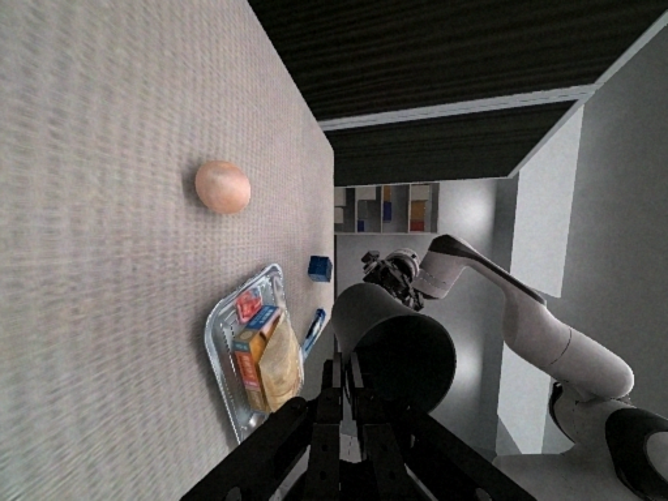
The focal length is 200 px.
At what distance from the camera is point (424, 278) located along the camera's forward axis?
0.520 m

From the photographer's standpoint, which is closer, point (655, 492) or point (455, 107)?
point (655, 492)

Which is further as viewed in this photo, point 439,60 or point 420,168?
point 420,168

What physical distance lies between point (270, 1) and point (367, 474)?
100.3cm

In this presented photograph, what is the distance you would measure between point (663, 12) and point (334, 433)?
129.5 centimetres

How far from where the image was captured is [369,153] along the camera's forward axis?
118.1 centimetres

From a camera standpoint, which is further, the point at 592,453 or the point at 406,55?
the point at 406,55

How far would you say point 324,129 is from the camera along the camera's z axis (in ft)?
3.431

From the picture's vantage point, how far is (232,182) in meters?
0.219

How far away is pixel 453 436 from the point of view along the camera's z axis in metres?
0.089

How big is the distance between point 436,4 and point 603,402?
1.032 metres

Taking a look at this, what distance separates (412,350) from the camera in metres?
0.196

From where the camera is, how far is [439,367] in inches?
6.58

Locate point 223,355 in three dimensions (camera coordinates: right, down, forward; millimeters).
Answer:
(-150, 143, 270)

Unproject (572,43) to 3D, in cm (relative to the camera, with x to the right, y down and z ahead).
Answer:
(77.4, -67.2, 64.3)

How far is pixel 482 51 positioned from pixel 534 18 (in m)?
0.126

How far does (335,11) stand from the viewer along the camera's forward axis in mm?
605
